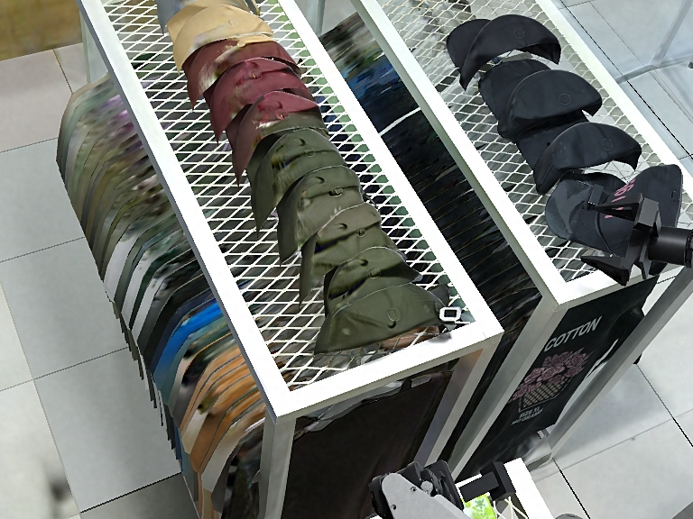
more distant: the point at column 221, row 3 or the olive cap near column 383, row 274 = point at column 221, row 3
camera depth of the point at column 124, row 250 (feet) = 6.2
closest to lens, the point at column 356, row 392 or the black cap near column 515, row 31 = point at column 356, row 392
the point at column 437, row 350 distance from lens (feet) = 4.8
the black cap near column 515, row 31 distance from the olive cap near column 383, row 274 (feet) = 2.0
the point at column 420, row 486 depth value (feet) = 3.5
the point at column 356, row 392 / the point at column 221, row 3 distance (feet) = 2.7
